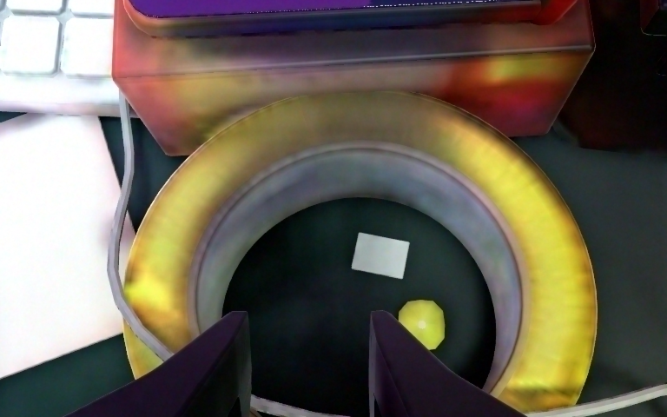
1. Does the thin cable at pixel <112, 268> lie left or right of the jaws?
Left for the thin cable at pixel <112, 268>.
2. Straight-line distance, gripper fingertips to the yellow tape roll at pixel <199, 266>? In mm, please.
65 mm away.
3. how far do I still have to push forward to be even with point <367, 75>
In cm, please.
7.8 cm in the pointing direction.
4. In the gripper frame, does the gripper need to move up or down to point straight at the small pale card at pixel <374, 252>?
In the tool frame, pointing straight at the small pale card at pixel <374, 252> requires the gripper to move down.
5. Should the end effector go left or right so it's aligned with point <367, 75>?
Pretty sure it's right.
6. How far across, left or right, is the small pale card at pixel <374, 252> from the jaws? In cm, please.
1.6 cm to the right, approximately.
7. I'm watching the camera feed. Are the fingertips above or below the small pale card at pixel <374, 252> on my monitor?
The fingertips appear below the small pale card at pixel <374, 252> in the frame.
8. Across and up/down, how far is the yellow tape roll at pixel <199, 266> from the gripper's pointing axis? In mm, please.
Move 28 mm to the left and 19 mm down.
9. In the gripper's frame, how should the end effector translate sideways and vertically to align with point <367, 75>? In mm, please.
The sideways and vertical offset from the gripper's axis to point <367, 75> is 12 mm to the right and 21 mm up.
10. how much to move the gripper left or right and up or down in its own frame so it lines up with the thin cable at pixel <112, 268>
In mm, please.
The sideways and vertical offset from the gripper's axis to the thin cable at pixel <112, 268> is 48 mm to the left and 18 mm down.
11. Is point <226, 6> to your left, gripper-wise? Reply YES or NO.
YES.
